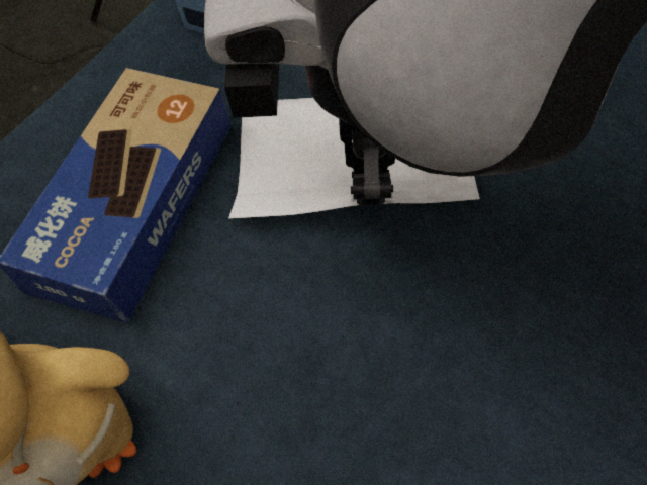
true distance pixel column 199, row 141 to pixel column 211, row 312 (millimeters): 148
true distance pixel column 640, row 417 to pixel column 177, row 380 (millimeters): 329
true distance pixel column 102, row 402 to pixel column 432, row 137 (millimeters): 313
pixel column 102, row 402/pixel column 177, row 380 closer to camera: pixel column 102, row 402
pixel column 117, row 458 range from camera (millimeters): 462
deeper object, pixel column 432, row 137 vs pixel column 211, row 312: pixel column 211, row 312
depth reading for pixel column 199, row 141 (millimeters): 558
